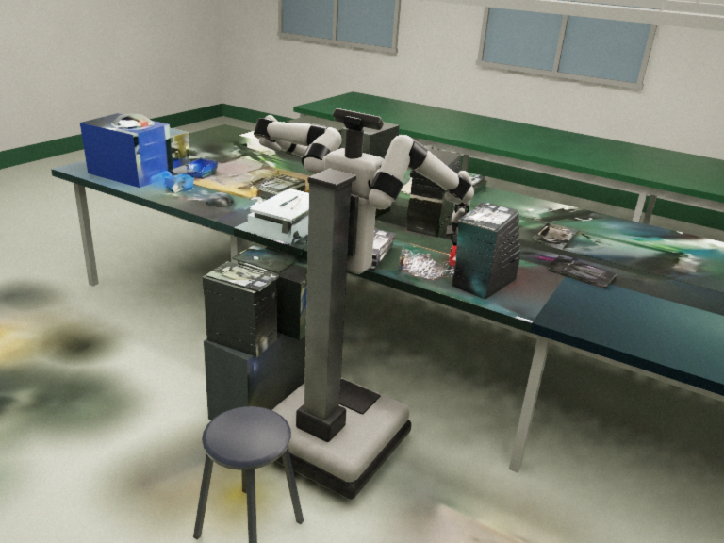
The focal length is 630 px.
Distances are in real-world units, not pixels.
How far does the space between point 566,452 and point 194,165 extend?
2.347 m

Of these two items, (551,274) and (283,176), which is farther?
(283,176)

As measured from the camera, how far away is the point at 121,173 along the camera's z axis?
128.36 inches

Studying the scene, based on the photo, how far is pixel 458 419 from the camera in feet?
9.538

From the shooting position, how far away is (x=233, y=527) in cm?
229.1

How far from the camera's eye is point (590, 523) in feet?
7.899

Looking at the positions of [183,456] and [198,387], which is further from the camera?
[198,387]

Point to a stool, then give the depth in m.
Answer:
[247, 432], 2.087 m

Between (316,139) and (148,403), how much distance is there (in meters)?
1.480

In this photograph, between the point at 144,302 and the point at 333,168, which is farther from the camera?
the point at 144,302

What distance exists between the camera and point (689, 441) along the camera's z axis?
9.399ft

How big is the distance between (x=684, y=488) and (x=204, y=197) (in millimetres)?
2529

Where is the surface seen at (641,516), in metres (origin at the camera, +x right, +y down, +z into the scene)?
(1.084, 0.948, 2.456)

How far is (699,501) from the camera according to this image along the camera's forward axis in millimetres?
2540

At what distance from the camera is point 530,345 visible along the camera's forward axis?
3504 millimetres

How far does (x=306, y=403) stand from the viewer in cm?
242.6

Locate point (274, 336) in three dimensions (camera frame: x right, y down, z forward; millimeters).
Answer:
(-363, 269, 2637)

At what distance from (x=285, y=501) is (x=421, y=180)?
1.451 m
